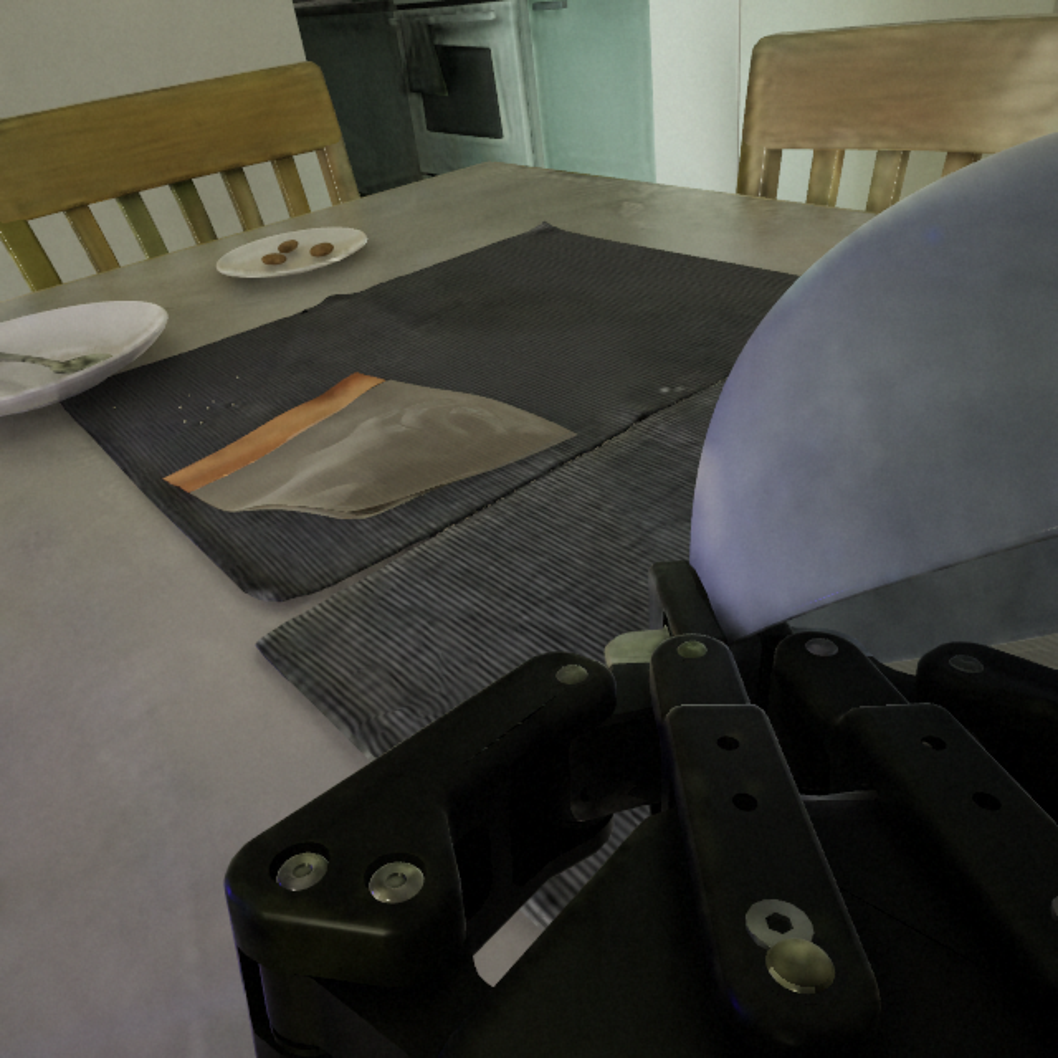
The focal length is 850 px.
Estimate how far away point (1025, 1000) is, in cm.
6.9
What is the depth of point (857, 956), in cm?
6.7
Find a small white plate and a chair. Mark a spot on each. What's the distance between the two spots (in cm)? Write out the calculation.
Small white plate: at (250, 266), depth ≈ 78.0 cm
Chair: at (192, 142), depth ≈ 97.6 cm
Offset in the image plane ≈ 24.2 cm
Depth offset = 97.6 - 78.0 = 19.6 cm
Straight-line distance = √(offset in the image plane² + depth offset²) = √(24.2² + 19.6²) = 31.1 cm
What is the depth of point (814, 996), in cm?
6.3
